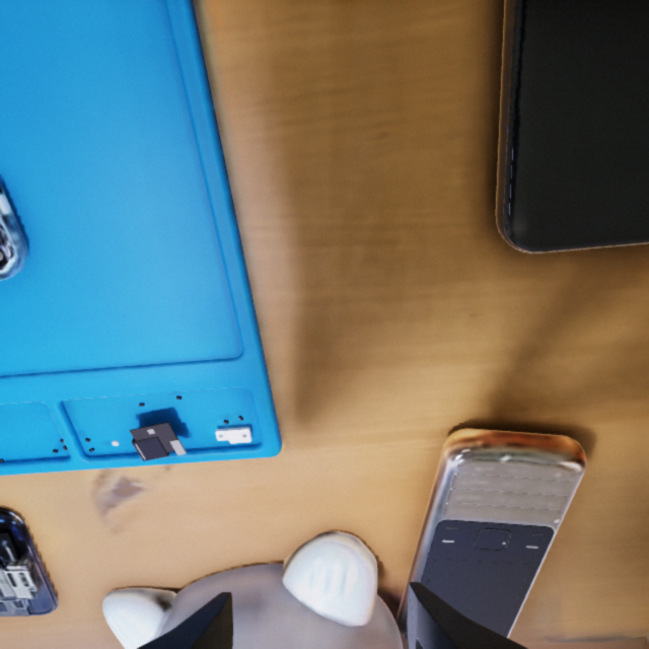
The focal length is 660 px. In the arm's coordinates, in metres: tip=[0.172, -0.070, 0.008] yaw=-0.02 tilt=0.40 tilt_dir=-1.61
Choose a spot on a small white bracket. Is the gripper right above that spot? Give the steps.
Small white bracket: at (234, 438)
Going straight down, the gripper lands at: (322, 447)
Error right in the picture: about -0.028 m
Error up in the picture: about 0.006 m
Picture right, in the arm's axes = (cos(yaw), sin(yaw)) = (cos(-0.02), sin(-0.02)) = (1.000, -0.020)
Picture up, in the arm's axes = (-sin(yaw), cos(yaw)) = (0.020, 1.000)
Move = error right * picture right + error up * picture up = -0.028 * (1.000, -0.020) + 0.006 * (0.020, 1.000) = (-0.028, 0.007) m
New position = tip + move = (0.172, -0.070) + (-0.028, 0.007) = (0.144, -0.063) m
Length of the move = sqrt((-0.028)^2 + 0.007^2) = 0.029 m
Lined up (within 0.02 m)? 0.029 >= 0.02, so no
